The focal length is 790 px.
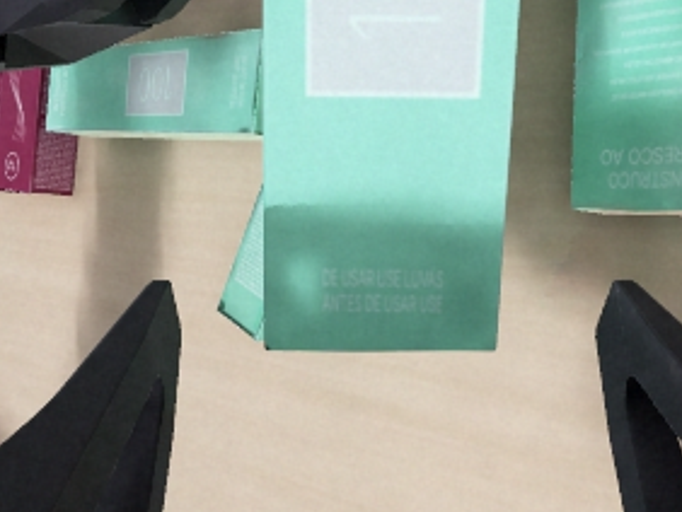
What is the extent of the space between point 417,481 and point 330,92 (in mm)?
225

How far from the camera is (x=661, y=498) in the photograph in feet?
0.375

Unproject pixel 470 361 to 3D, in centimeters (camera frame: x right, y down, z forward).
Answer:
(5.1, 4.1, 31.4)

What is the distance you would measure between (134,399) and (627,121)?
0.633 ft

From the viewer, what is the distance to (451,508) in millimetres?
319

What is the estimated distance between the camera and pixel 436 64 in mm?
143

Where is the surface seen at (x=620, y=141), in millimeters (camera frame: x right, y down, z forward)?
(88, -36, 246)

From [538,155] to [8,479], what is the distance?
247 millimetres

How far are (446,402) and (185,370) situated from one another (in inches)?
6.39

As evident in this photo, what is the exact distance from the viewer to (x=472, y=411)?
1.026 ft

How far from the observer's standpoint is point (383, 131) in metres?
0.146

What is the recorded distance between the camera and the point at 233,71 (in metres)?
0.358

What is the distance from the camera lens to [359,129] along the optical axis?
0.146m

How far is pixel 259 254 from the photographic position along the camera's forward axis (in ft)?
1.058

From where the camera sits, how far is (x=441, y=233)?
0.151 metres

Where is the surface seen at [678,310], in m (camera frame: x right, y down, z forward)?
(0.113, 0.018, 0.264)
